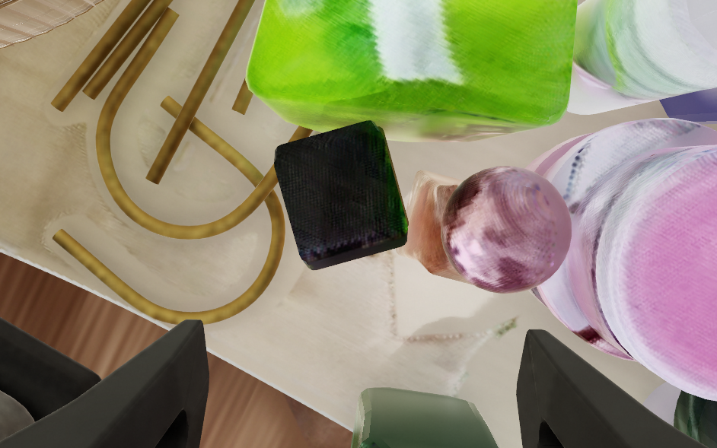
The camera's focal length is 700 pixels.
Query: Roughly how far is the loose gold rod at [238, 20] from pixel [454, 208] in the actual scene? Reply in plain English.
Result: The distance of the loose gold rod at [238, 20] from pixel [454, 208] is about 12.9 centimetres.
Query: How far is the loose gold rod at [238, 20] from me, looking through this camera? Reply in plain English.
Result: Seen from the camera, the loose gold rod at [238, 20] lies at a depth of 26.2 centimetres.
Query: Compute the depth of pixel [500, 185] in camera coordinates. Reply in plain English.
Result: The range from the camera to pixel [500, 185] is 17.5 centimetres.
Query: What distance is pixel [490, 74] from the camera at? Reply in plain English.
Result: In camera coordinates, pixel [490, 74] has a depth of 18.4 centimetres.
Query: Estimate the camera's range to pixel [517, 106]. Reply in plain English.
Result: Pixel [517, 106] has a depth from the camera of 18.8 centimetres.
Query: How far are pixel [490, 74] and pixel [595, 170] from each other? Reply in plain English.
Result: From pixel [490, 74] to pixel [595, 170] it is 5.0 centimetres.
Query: depth of pixel [352, 64]
Reply in plain English.
Result: In this image, the depth of pixel [352, 64] is roughly 18.6 centimetres.
Query: Let me know the depth of pixel [595, 170]. Reply in plain English.
Result: In camera coordinates, pixel [595, 170] has a depth of 20.9 centimetres.
